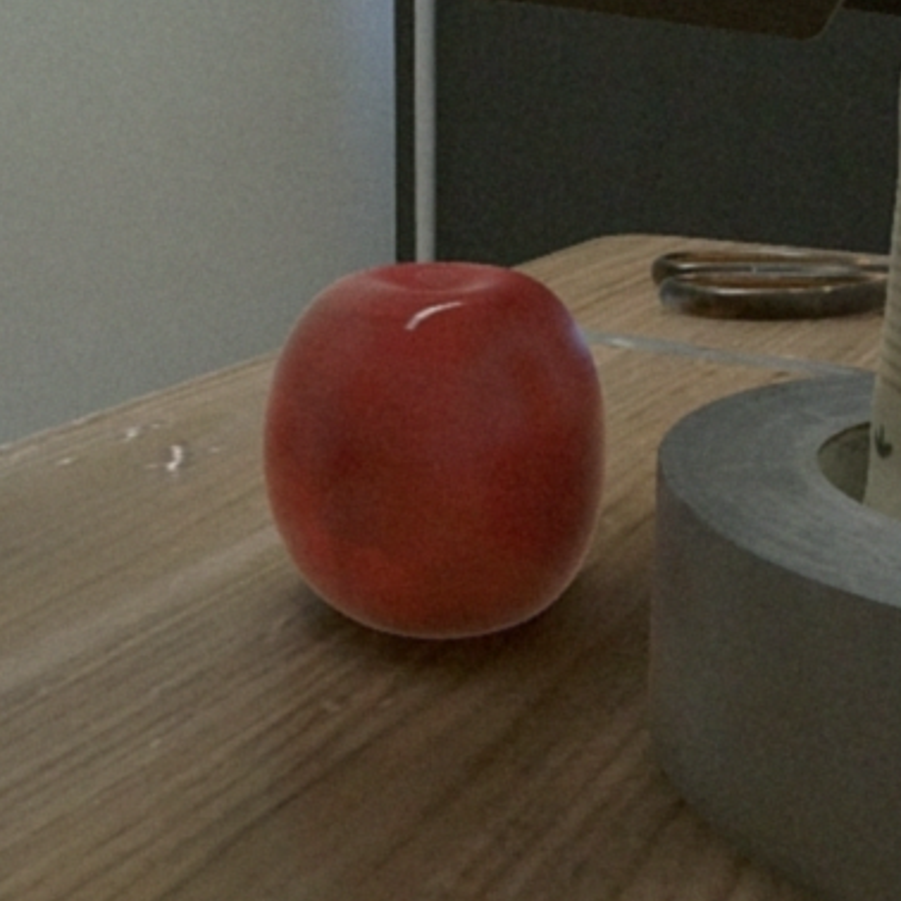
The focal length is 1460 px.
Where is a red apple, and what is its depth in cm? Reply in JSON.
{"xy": [418, 437], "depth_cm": 27.2}
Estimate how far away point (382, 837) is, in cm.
23.1
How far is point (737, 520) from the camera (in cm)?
22.4
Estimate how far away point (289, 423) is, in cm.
29.1
